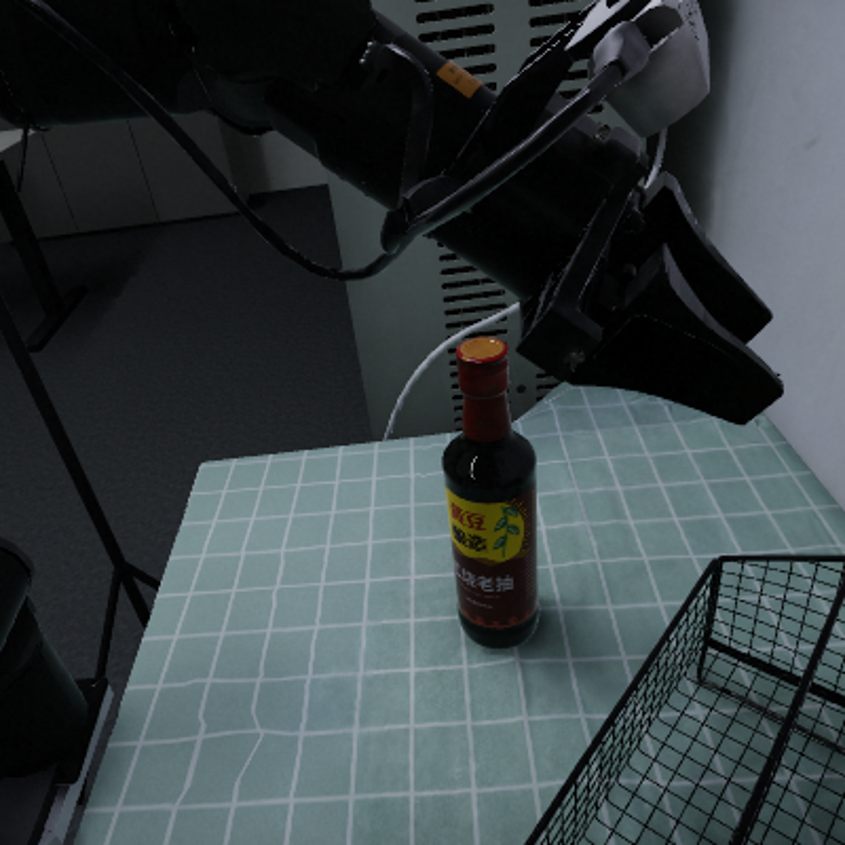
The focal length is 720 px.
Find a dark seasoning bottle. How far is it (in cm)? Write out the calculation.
Position in the image: (482, 569)
Endpoints: (446, 493), (536, 491)
Size in pixels = √((536 − 446)² + (493 − 491)²) = 90 px
Physical size ≈ 5.9 cm
Depth = focal length × physical size ÷ size in pixels = 720 × 5.9 ÷ 90 = 47.2 cm
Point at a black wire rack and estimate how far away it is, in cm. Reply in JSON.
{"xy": [746, 822], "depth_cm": 28.1}
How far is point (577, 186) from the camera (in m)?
0.25
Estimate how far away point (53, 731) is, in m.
0.47
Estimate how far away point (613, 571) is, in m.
0.59
